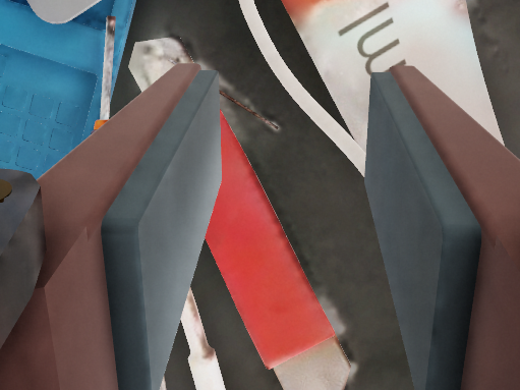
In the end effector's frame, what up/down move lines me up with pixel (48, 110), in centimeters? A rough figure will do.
You'd move 2 centimeters down.
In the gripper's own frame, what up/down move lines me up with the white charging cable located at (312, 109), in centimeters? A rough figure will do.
The gripper should go 1 centimeter down.
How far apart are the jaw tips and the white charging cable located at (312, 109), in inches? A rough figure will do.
roughly 2 inches
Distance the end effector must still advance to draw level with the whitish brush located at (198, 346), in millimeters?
Still 62 millimeters.
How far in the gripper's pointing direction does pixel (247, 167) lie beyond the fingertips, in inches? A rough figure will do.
Around 3 inches forward.
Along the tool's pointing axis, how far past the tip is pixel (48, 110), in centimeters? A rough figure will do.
Something like 9 centimeters.
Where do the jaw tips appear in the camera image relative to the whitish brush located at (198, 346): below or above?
The jaw tips appear above the whitish brush located at (198, 346) in the camera image.
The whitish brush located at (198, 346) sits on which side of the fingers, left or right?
Pretty sure it's left.
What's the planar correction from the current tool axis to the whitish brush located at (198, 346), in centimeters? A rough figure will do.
You'd move 3 centimeters to the left and 9 centimeters down.
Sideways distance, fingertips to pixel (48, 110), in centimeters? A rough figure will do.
Looks like 7 centimeters to the left.
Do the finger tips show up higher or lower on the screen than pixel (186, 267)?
The finger tips are higher in the camera image.
